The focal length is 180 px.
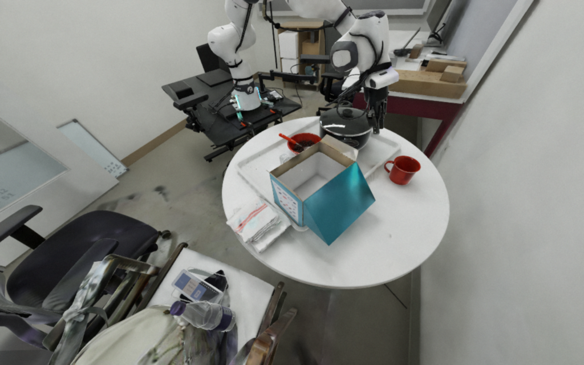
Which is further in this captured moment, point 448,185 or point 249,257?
point 249,257

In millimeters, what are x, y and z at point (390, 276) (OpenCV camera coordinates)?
(277, 264, 509)

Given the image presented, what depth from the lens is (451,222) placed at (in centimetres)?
94.3

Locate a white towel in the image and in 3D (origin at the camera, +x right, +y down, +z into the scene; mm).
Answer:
(275, 222), at (-54, 129, 585)

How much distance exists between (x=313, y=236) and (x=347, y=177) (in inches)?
8.70

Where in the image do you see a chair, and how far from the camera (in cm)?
(110,266), 53.1 cm

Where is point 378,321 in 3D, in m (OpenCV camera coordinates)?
(0.491, 0.789, 1.033)

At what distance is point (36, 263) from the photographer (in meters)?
0.82

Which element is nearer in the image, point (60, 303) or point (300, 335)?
point (60, 303)

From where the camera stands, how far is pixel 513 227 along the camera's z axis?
593 mm

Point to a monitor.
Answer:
(441, 4)

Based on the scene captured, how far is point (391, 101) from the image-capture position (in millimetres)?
1303

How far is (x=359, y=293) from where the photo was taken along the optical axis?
1127 mm

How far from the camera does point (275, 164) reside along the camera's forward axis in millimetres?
832

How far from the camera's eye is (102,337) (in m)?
0.44

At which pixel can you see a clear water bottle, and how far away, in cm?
(210,318), 50.7 cm

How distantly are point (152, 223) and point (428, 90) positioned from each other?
229.0 centimetres

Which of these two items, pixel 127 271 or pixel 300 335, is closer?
pixel 300 335

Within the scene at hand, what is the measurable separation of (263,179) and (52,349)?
0.72m

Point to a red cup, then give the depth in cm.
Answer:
(406, 167), 73.4 cm

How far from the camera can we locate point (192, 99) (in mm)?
831

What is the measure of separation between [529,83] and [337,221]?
0.96 meters

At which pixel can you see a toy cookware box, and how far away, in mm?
(323, 203), 512 mm
